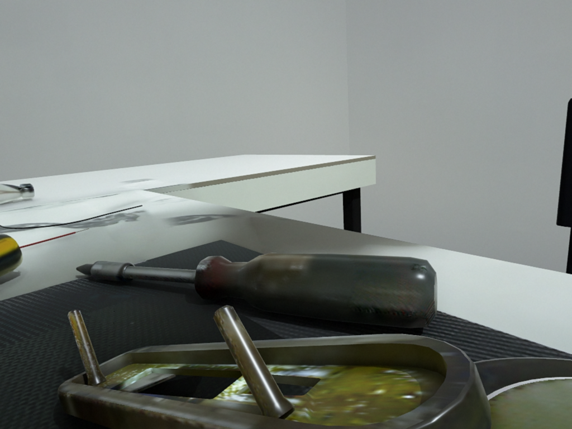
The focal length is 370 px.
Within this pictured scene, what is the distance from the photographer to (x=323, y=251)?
0.646 feet

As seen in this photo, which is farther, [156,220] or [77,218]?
[77,218]

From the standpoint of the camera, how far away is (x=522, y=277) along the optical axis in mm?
149

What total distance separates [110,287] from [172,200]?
0.235m

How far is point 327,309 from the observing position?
0.382 feet

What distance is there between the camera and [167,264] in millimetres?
191

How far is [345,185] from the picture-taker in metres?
0.766

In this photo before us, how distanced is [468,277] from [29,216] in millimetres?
377

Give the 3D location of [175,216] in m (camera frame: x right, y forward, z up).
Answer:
(-0.092, 0.310, -0.002)

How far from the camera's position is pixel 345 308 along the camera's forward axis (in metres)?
0.113

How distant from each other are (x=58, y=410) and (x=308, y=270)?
0.246 ft

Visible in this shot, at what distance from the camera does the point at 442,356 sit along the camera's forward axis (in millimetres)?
39

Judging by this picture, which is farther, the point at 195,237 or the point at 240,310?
the point at 195,237

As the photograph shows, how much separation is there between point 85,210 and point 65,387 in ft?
1.038

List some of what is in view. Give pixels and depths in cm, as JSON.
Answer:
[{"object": "long dark screwdriver", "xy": [331, 294], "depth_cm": 11.4}]

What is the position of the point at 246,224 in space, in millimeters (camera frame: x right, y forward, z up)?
(-28, 267, -7)

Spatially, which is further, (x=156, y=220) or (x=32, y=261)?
(x=156, y=220)

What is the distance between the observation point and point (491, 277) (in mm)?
151
